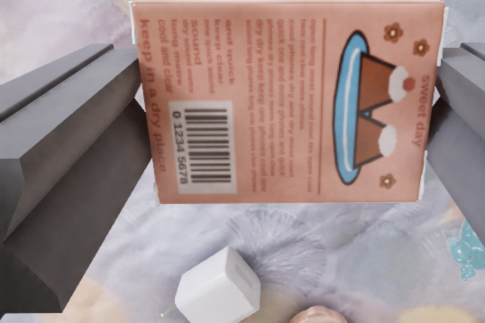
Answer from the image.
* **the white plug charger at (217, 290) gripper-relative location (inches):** left: 1.2 / down: 4.1 / forward: 2.2
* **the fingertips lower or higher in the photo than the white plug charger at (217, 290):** higher
